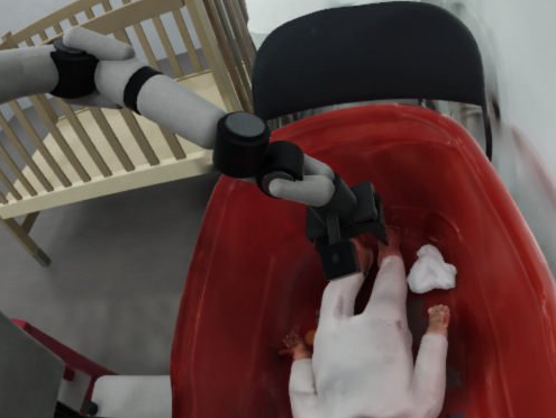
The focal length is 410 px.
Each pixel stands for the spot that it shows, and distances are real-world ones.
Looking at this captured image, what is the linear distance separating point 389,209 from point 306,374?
344mm

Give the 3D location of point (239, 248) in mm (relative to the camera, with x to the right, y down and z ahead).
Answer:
(-66, 68, 703)

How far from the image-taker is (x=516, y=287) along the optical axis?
0.459 metres

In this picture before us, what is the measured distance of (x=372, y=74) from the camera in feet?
2.357

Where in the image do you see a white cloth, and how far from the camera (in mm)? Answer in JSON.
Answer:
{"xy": [425, 278], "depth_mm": 651}

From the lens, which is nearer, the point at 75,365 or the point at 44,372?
the point at 44,372

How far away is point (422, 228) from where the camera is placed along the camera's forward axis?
731 mm

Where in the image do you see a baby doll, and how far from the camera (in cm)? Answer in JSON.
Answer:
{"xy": [365, 417], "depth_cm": 47.3}

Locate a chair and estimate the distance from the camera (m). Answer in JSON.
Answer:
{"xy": [375, 36], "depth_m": 0.700}

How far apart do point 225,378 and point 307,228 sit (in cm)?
24.5

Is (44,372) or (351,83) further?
(351,83)

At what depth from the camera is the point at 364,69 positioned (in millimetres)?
720

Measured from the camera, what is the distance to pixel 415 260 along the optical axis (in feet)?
2.316

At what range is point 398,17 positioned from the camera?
67.9cm

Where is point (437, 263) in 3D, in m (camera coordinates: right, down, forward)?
(0.268, 0.094, 0.659)

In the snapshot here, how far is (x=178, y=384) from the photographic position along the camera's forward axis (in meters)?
0.476

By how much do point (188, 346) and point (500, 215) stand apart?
0.437 metres

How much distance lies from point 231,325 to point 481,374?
0.383 meters

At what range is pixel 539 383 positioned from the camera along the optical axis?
38.2cm

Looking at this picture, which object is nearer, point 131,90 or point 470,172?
point 131,90
